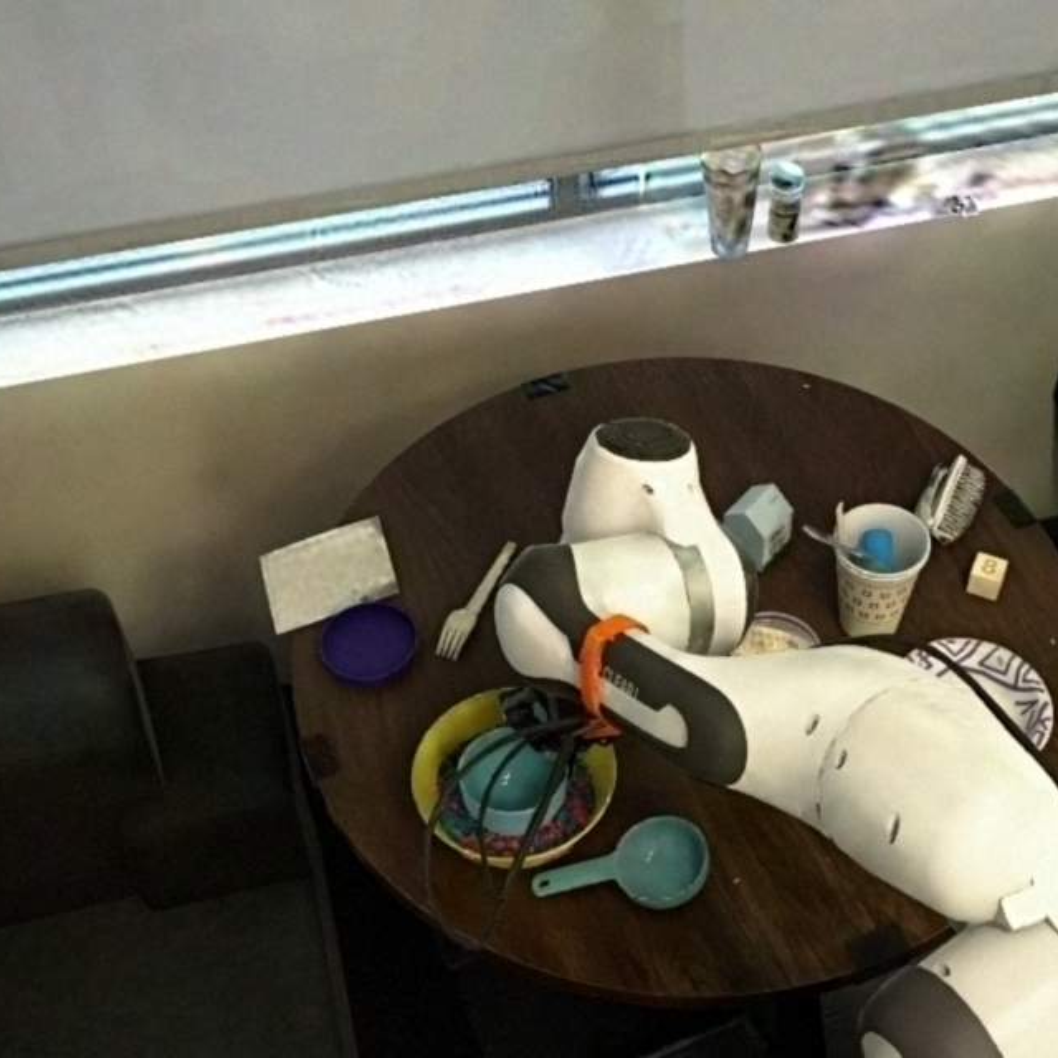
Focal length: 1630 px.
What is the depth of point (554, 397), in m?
1.80
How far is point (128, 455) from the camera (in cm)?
224.5
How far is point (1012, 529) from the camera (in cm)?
167.0
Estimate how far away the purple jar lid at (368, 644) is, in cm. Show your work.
Real size ≈ 9.4 cm
Endpoints: (322, 660), (416, 628)
Apparent size = √((416 - 322)² + (660 - 628)²) = 99 px
Distance from the camera = focal length × real size / apparent size = 1630 × 9.4 / 99 = 154.8 cm
